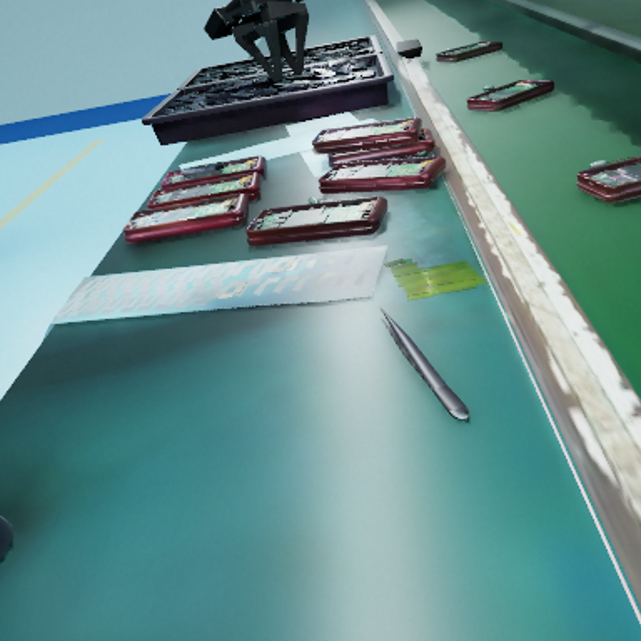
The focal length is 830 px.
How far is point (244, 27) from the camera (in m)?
1.084
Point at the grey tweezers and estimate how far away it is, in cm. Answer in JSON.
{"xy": [463, 413], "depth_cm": 38.5}
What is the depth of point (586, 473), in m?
0.336
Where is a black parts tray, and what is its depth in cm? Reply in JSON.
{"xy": [182, 107], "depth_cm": 120.1}
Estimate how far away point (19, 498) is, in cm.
39.2
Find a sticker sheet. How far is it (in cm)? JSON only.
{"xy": [139, 292], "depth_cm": 61.2}
